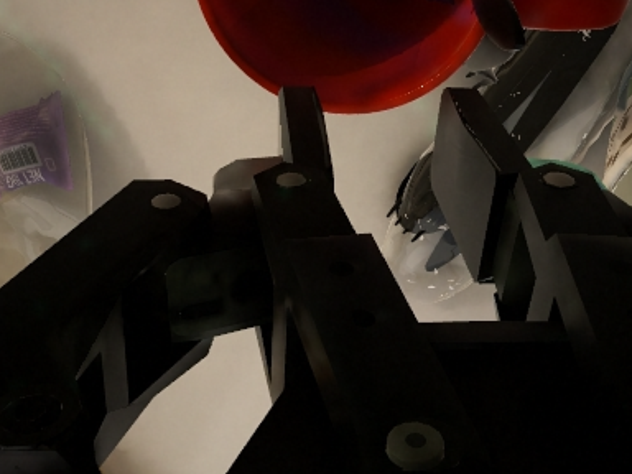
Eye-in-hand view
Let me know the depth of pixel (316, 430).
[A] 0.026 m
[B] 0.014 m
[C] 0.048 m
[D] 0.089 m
D
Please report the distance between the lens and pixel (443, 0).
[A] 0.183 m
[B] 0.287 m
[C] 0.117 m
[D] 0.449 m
B
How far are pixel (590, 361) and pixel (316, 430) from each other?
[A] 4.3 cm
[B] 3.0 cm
B
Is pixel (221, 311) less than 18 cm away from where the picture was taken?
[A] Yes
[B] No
A
